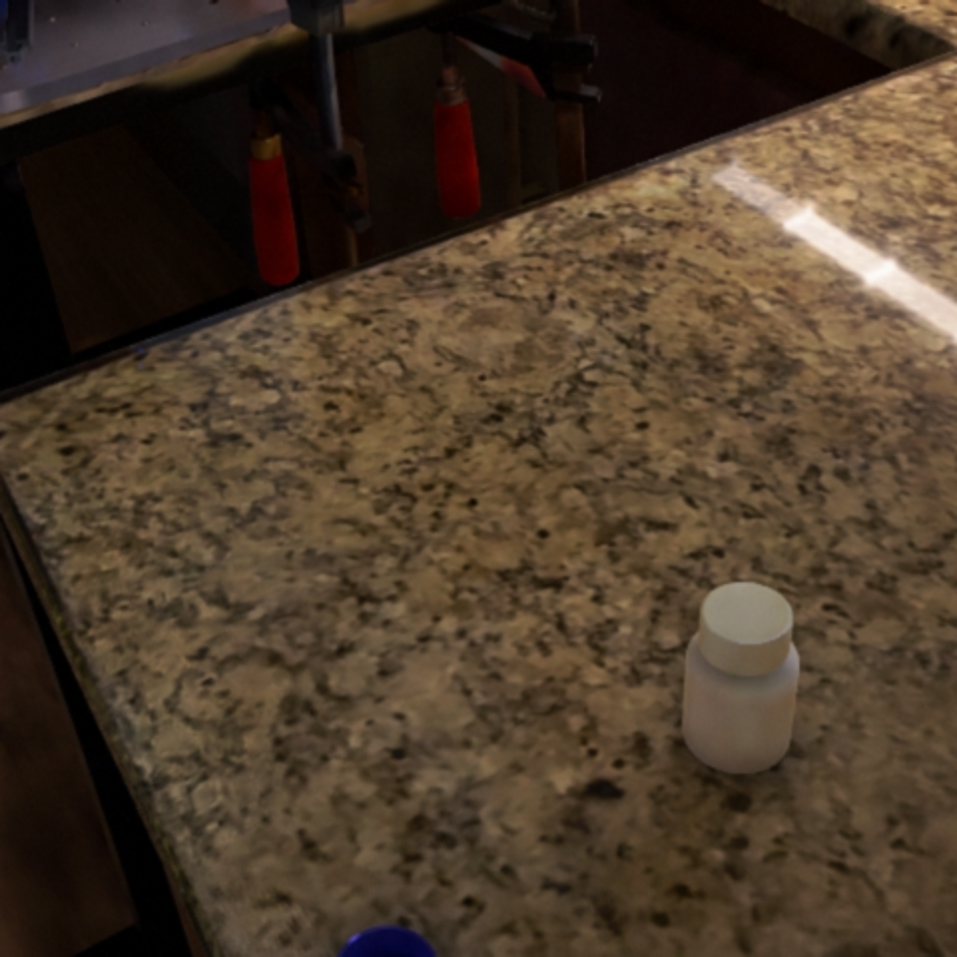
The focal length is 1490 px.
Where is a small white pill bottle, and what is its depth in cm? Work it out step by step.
Location: (758, 736)
Opposite edges: (683, 697), (793, 711)
Span in pixels = sqrt((793 - 683)**2 + (711 - 697)**2) = 111 px
Real span ~ 3.3 cm
Distance = focal length * real span / span in pixels = 1490 * 3.3 / 111 = 44.3 cm
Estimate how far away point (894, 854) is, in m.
0.441
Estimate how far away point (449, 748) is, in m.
0.490
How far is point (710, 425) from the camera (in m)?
0.597
